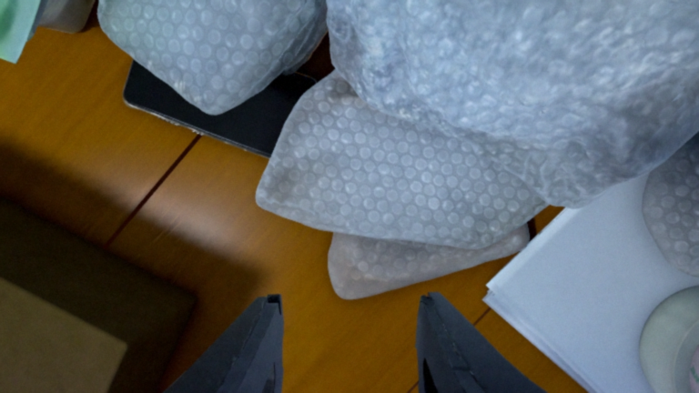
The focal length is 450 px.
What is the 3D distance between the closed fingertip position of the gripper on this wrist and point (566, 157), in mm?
231

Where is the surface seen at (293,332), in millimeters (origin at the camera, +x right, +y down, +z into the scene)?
(-50, 123, 405)

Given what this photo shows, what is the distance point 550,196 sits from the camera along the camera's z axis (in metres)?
0.31

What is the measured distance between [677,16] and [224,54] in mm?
250

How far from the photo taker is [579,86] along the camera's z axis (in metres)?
0.24

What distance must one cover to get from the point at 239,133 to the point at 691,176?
0.35 m

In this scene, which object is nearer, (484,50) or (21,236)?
(484,50)

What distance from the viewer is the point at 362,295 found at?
15.23 inches

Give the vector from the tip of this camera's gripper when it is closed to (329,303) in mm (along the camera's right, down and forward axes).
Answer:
(-17, 69, 301)

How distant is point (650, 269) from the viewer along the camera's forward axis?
0.37 meters

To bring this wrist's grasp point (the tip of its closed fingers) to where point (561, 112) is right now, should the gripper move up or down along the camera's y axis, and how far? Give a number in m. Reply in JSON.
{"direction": "up", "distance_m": 0.074}

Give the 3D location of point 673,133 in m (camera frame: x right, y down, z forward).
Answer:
(0.175, -0.034, 0.243)

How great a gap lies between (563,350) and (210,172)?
340mm

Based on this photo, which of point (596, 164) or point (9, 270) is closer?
point (596, 164)

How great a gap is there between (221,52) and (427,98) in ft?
0.46

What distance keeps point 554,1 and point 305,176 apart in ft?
0.69

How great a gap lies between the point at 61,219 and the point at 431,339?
440 millimetres

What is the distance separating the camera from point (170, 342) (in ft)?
1.27

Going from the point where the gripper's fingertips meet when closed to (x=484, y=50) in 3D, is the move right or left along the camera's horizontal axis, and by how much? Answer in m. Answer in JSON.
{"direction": "right", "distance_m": 0.073}

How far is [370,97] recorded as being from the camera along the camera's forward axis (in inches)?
12.98

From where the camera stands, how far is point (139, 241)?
41.3cm

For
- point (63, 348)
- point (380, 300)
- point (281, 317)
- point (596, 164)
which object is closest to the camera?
point (281, 317)

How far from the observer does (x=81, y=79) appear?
0.41m

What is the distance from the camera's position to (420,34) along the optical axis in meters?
0.26

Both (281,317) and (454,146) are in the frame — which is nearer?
(281,317)

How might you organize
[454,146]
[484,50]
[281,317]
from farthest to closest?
[454,146] → [484,50] → [281,317]

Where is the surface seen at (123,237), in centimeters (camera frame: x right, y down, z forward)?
(-20.8, 3.8, 41.4)
